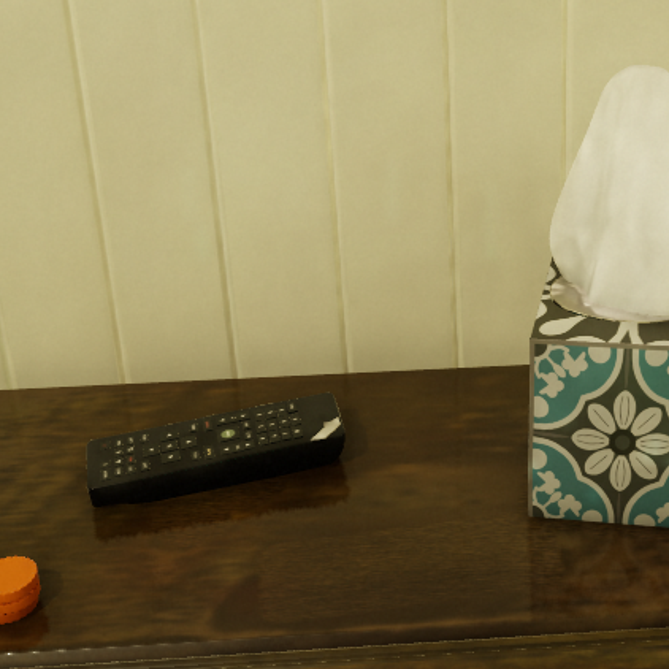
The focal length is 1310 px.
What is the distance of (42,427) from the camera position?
3.164 feet

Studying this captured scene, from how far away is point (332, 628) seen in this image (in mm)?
770

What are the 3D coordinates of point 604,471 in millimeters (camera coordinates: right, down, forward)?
(164, 83, 797)

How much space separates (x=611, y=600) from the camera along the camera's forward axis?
765 mm

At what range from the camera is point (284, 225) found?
95.7cm

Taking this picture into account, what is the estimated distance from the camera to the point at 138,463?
2.889 feet

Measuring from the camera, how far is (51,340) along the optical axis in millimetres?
1012

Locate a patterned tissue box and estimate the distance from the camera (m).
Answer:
(606,343), 0.755 m

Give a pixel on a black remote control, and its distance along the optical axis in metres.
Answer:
(295,425), 0.893 metres

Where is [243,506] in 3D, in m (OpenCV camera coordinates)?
(-0.055, 0.107, 0.869)

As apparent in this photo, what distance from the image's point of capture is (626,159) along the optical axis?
779 mm

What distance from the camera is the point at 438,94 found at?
900 millimetres
